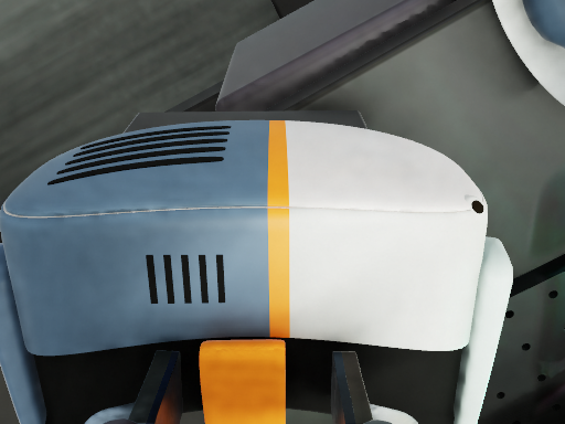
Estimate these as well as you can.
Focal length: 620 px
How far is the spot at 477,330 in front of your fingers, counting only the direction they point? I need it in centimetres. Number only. 1.7
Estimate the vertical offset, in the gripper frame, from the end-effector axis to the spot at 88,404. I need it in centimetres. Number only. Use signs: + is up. -1.7
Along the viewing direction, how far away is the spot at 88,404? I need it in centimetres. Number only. 20.5
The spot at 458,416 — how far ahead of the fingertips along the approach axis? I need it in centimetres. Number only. 2.1
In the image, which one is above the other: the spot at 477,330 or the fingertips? the spot at 477,330
